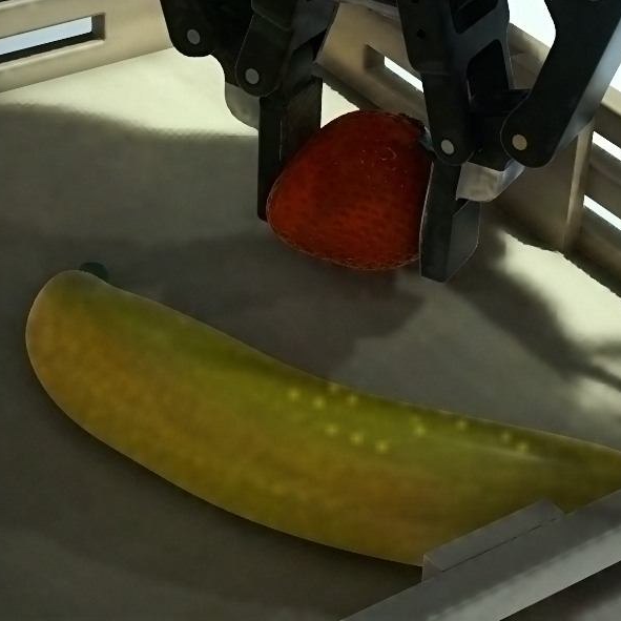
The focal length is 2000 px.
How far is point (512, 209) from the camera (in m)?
0.57
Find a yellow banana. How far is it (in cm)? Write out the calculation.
Position in the image: (173, 397)
Opposite edges: (295, 535), (348, 387)
Apparent size = √((348 - 295)² + (535 - 387)²) = 157 px
Actual size ≈ 3.5 cm
Depth = focal length · actual size / apparent size = 2000 · 3.5 / 157 = 44.6 cm
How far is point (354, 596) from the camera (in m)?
0.43
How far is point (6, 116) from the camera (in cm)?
59.8
